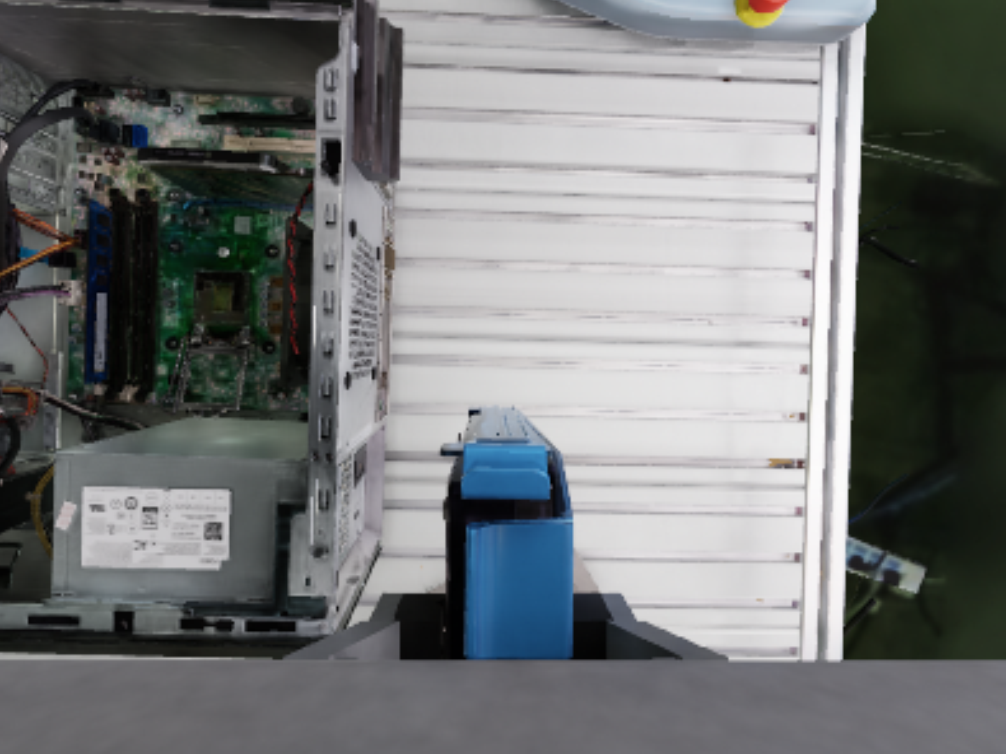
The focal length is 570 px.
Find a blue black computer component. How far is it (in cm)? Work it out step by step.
Pixel: (497, 449)
Endpoints: (445, 534), (572, 531)
Apparent size = √((572 − 445)² + (534 − 531)²) = 127 px
Actual size ≈ 2.5 cm
Depth = focal length × actual size / apparent size = 570 × 2.5 / 127 = 11.2 cm
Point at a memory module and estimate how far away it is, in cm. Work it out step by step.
Pixel: (95, 225)
Endpoints: (95, 379), (100, 206)
Apparent size = √((100 − 95)² + (379 − 206)²) = 173 px
Actual size ≈ 12.8 cm
Depth = focal length × actual size / apparent size = 570 × 12.8 / 173 = 42.2 cm
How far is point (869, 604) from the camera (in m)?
1.302
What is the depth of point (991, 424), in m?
1.316
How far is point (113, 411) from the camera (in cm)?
45.9
